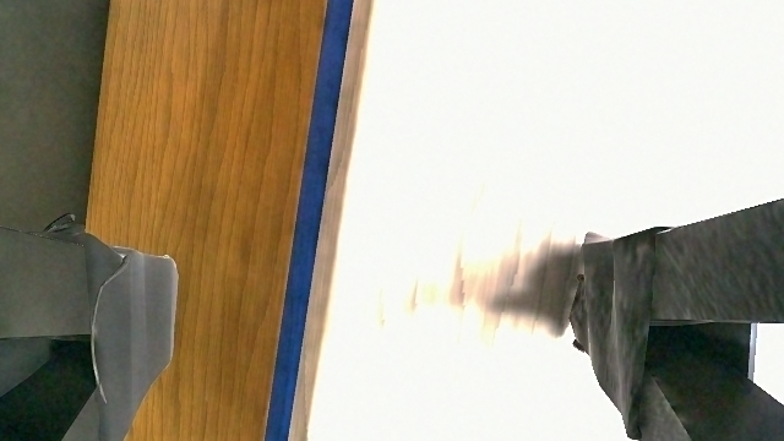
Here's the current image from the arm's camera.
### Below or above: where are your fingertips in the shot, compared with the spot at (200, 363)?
The fingertips appear above the spot at (200, 363) in the shot.

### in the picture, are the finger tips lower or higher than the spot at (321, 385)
The finger tips are higher in the picture.

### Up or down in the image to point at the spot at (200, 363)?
The gripper should go down.

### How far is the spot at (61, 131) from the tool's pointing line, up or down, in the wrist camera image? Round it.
Target offset 1 cm up.

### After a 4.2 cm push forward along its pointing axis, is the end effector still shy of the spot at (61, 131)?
yes

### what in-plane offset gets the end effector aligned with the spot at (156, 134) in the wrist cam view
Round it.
Approximately 4 cm left and 1 cm up.

